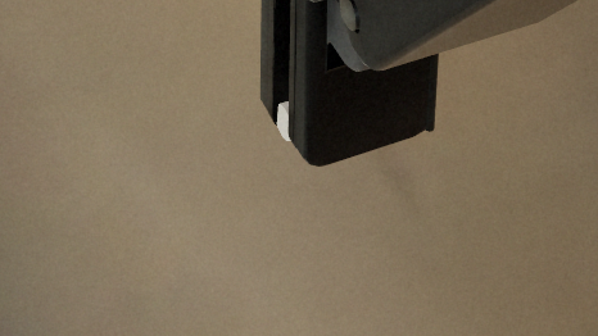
Where along the depth axis is the surface at column 273, row 13, counting from the camera? Looks like 17.3 inches.
Camera distance of the surface at column 417, row 104? Maybe 17.8 inches.
distance from camera to the surface at column 320, row 40? Roughly 17.1 inches.
Please verify whether the lens is less than 10 inches from the surface at column 385, row 53. Return a boolean. False
Judge whether the surface at column 407, row 73 lies more than 13 inches away from the camera. Return a boolean. True
